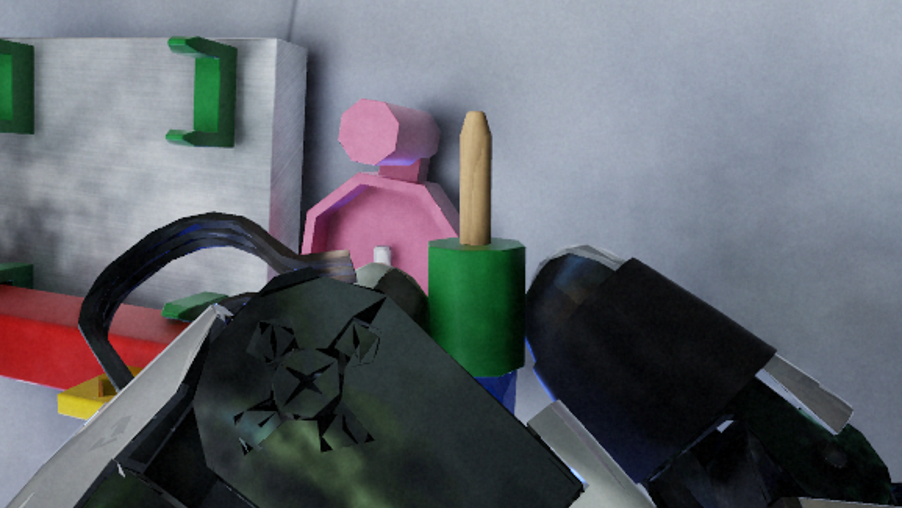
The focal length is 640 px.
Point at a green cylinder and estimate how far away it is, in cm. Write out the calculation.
Pixel: (491, 327)
Opposite edges: (477, 111), (477, 376)
Apparent span = 376 - 111 = 265 px
True span ≈ 4.8 cm
Distance from the camera = focal length × true span / apparent span = 640 × 4.8 / 265 = 11.6 cm
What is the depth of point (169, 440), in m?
0.04
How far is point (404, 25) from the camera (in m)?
0.22
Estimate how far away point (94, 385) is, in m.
0.17
